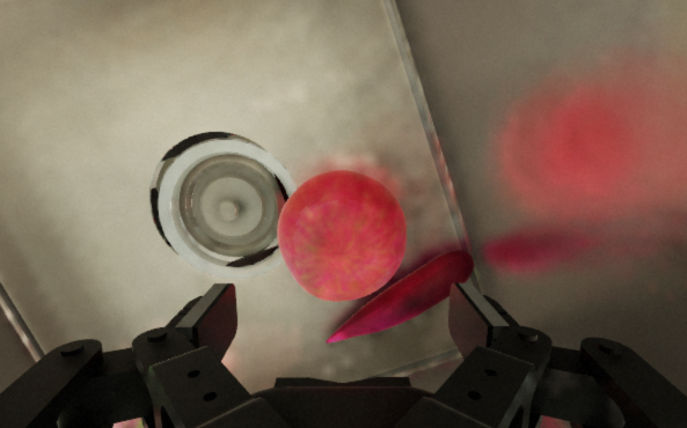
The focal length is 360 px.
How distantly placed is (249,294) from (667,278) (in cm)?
25.8

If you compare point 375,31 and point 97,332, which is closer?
point 375,31

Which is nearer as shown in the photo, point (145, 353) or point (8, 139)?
point (145, 353)

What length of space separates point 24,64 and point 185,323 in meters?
0.267

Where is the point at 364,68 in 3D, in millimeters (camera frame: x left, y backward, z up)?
(-15, -257, 103)

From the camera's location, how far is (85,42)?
253 mm

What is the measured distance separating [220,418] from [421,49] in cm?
23.1

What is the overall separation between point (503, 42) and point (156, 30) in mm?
229

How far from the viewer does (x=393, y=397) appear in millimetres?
76

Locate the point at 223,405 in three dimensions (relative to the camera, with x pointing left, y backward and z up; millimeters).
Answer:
(22, -66, -35)

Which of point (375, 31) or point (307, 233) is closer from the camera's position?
point (307, 233)

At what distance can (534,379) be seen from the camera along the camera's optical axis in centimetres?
8.2

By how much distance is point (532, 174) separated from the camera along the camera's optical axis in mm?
148

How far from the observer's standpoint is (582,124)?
108 millimetres

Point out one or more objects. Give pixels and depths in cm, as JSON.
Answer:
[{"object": "sink strainer", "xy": [226, 214], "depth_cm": 27.0}, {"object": "red fruit", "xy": [319, 228], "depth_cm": 20.8}, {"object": "dark red elongated vegetable", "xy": [413, 297], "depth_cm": 26.3}]

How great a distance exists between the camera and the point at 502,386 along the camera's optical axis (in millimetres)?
71

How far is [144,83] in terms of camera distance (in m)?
0.258

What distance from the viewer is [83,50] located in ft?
0.833
